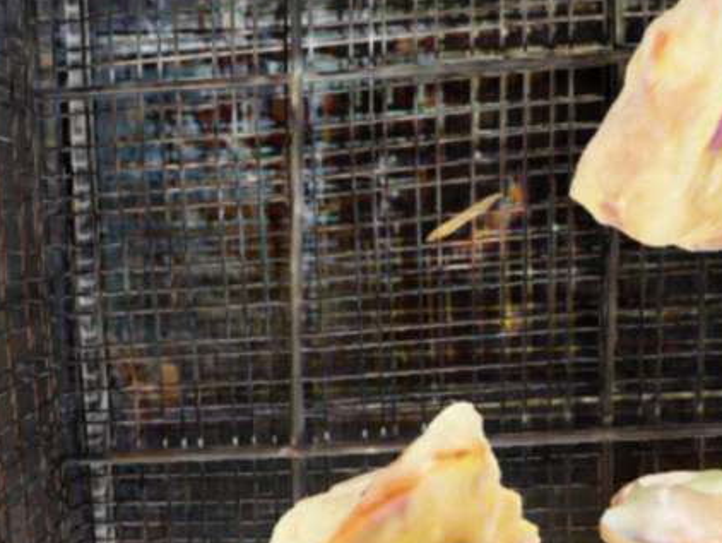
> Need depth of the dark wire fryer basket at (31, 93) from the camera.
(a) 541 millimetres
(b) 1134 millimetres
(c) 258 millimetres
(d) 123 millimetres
c
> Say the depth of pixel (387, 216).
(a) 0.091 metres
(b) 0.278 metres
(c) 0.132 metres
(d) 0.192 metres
b
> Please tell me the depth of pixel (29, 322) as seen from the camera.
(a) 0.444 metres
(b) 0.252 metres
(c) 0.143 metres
b
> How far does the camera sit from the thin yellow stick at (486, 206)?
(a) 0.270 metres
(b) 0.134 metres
a
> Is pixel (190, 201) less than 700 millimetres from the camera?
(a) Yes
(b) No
a
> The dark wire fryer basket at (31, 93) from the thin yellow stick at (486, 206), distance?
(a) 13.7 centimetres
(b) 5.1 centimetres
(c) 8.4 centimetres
a
